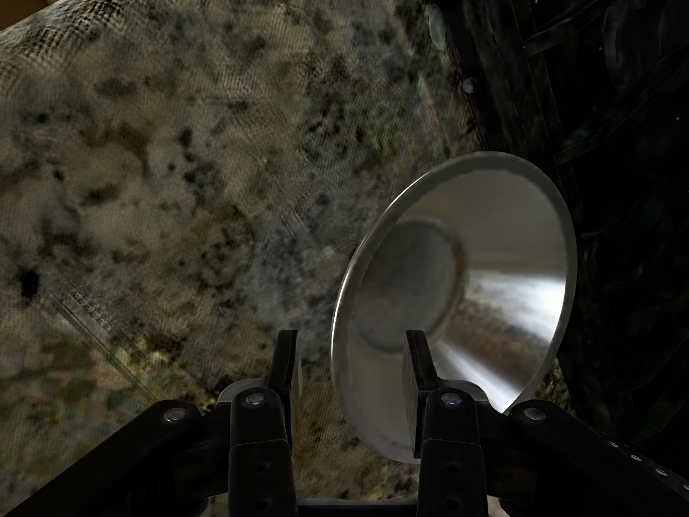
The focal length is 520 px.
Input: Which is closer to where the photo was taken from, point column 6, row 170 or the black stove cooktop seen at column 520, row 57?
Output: Point column 6, row 170, it seems.
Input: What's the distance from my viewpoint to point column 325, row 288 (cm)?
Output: Roughly 24.3 cm.
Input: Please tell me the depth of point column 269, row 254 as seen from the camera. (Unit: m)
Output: That's 0.224 m.
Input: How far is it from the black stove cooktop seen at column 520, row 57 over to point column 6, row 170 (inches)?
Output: roughly 8.3 in
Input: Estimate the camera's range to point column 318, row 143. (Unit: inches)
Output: It's about 8.8 in away.
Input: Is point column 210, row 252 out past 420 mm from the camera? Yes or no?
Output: no
